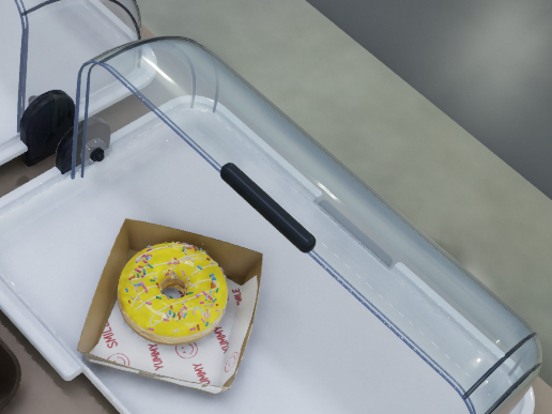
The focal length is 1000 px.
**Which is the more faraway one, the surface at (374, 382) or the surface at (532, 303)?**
surface at (532, 303)

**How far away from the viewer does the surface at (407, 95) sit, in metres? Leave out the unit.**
2.42

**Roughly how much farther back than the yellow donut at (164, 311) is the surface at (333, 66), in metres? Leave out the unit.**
1.59

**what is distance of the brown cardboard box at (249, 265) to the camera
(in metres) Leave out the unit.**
0.91

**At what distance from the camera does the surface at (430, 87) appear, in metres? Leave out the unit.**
2.45

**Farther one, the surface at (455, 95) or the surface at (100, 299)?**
surface at (455, 95)

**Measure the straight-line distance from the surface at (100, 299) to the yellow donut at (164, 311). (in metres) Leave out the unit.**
0.06

